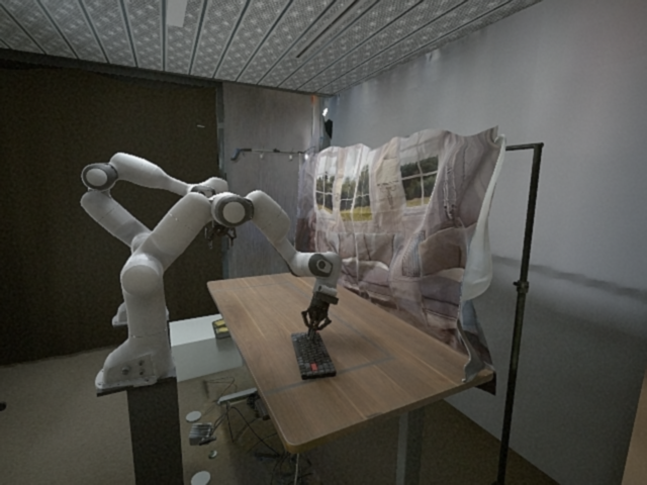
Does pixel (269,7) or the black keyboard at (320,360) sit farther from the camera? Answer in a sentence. Pixel (269,7) is further.
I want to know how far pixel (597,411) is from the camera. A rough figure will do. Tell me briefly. 1.5 metres, roughly.
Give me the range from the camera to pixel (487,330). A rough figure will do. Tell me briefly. Maybe 2.0 metres.
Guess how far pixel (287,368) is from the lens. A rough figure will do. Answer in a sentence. I'd estimate 1.1 metres.
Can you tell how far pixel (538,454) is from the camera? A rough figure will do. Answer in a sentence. Pixel (538,454) sits about 1.8 metres away.
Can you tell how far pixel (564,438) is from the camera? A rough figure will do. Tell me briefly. Depth: 1.7 metres.
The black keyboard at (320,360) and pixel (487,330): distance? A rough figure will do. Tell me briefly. Somewhere around 1.3 metres.
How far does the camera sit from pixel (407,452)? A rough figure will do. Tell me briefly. Roughly 1.0 metres.
